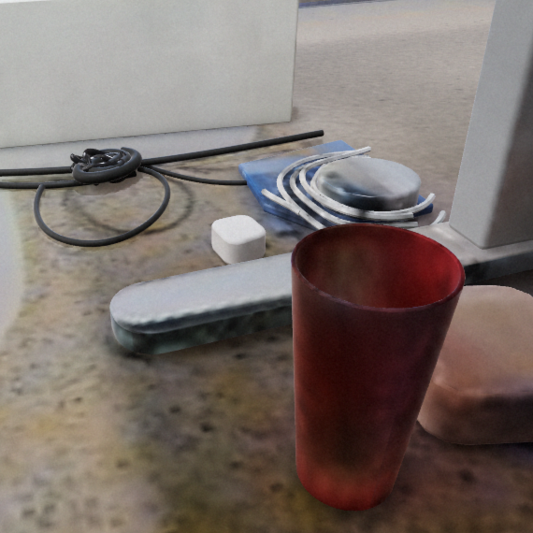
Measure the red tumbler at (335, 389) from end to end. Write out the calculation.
Actual size ≈ 15.9 cm
Edge pixels: (302, 485), (393, 226)
Size in pixels = √((393 - 302)² + (485 - 226)²) = 275 px
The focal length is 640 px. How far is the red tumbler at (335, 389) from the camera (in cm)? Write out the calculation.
Depth = focal length · actual size / size in pixels = 640 · 15.9 / 275 = 37.0 cm
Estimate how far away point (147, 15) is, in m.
0.82
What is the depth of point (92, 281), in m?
0.58
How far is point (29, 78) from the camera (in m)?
0.83
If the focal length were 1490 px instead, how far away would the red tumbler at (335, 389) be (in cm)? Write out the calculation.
Depth = focal length · actual size / size in pixels = 1490 · 15.9 / 275 = 86.1 cm
